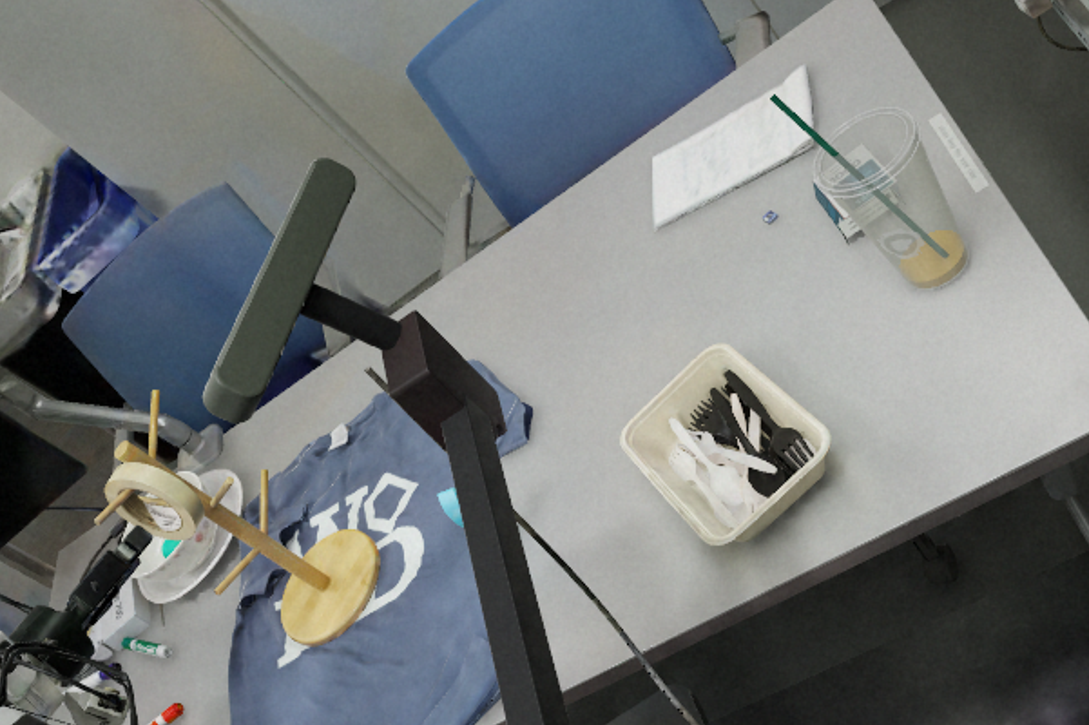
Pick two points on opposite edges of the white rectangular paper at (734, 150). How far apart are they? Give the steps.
Actual span ~ 21.5 cm
Opposite edges: (652, 202), (811, 104)
Apparent span = sqrt((811 - 652)**2 + (202 - 104)**2) = 187 px
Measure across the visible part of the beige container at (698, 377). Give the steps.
Actual span ~ 15.0 cm
Opposite edges: (670, 501), (784, 392)
Apparent span = sqrt((784 - 670)**2 + (501 - 392)**2) = 158 px
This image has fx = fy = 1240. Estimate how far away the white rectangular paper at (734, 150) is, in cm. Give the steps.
Distance = focal length * actual span / apparent span = 1240 * 21.5 / 187 = 142.6 cm
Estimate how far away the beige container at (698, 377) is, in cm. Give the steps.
Distance = focal length * actual span / apparent span = 1240 * 15.0 / 158 = 117.7 cm
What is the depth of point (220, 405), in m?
0.67
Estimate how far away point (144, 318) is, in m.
2.37
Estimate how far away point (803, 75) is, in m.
1.48
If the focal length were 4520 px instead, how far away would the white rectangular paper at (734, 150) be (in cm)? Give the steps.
Distance = focal length * actual span / apparent span = 4520 * 21.5 / 187 = 519.7 cm
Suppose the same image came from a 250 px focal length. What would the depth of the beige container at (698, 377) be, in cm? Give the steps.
Distance = focal length * actual span / apparent span = 250 * 15.0 / 158 = 23.7 cm
